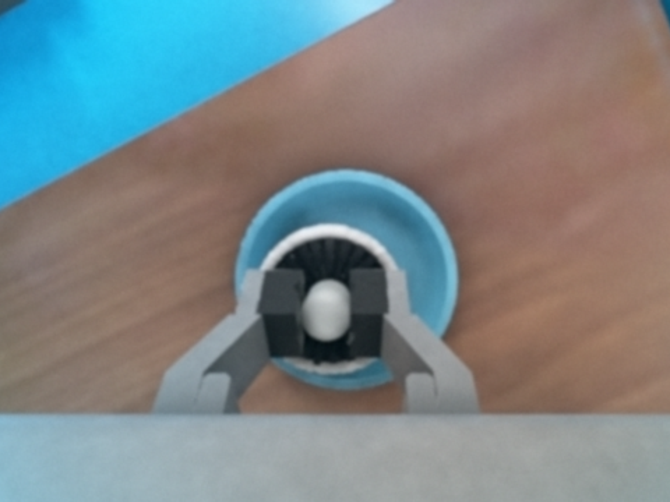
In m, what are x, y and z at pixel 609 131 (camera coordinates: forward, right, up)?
(0.162, 0.097, 0.042)

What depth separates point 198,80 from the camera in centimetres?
20.5

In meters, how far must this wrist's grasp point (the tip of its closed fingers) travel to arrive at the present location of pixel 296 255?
0.015

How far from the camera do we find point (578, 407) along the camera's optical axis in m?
0.174

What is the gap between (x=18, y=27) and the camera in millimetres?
206

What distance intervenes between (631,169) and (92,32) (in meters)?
0.223

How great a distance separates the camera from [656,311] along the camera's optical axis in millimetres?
169

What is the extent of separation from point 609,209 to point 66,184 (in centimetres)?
19.6

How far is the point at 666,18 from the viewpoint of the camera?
157 mm

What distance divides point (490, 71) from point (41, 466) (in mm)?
164

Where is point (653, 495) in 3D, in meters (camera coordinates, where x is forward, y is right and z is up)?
(0.070, 0.049, -0.037)

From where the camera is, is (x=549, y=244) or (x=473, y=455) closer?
(x=473, y=455)

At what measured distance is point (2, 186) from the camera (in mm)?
215

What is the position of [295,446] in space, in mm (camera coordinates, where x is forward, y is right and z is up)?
(77, -6, -32)

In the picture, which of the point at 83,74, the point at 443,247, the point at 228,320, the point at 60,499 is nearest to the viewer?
the point at 60,499

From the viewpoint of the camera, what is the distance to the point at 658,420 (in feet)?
0.260

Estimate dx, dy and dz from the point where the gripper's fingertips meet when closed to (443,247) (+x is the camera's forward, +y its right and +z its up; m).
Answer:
(0.021, 0.037, 0.010)

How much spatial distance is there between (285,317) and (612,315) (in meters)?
0.128

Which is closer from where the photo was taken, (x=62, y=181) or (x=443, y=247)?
(x=443, y=247)

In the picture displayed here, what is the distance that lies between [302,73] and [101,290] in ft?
0.354

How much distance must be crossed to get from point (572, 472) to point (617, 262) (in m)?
0.119

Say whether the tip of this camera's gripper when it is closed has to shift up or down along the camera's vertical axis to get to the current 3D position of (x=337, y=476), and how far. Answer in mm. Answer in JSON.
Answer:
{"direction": "down", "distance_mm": 26}

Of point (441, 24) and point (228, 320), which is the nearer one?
point (228, 320)

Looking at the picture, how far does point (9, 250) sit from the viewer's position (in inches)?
6.94

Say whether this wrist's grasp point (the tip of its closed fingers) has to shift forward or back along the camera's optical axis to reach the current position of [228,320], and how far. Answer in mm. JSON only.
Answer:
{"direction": "back", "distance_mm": 21}

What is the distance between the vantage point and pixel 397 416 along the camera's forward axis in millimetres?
83

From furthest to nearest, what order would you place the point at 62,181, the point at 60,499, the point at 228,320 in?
the point at 62,181
the point at 228,320
the point at 60,499
